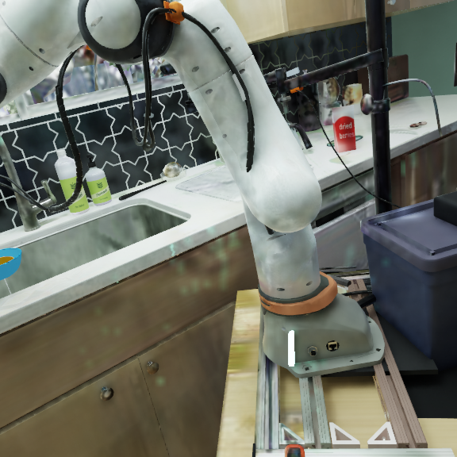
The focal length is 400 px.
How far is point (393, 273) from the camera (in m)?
0.716
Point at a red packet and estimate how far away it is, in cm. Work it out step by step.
Position in the image: (345, 144)
Opposite edges: (342, 106), (345, 151)
Size in pixels = √((345 - 342)² + (151 - 106)²) = 45 px
Real size ≈ 15.6 cm
Depth = focal length × real size / size in pixels = 400 × 15.6 / 45 = 138.7 cm
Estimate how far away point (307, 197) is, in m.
0.549
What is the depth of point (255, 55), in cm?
175.4
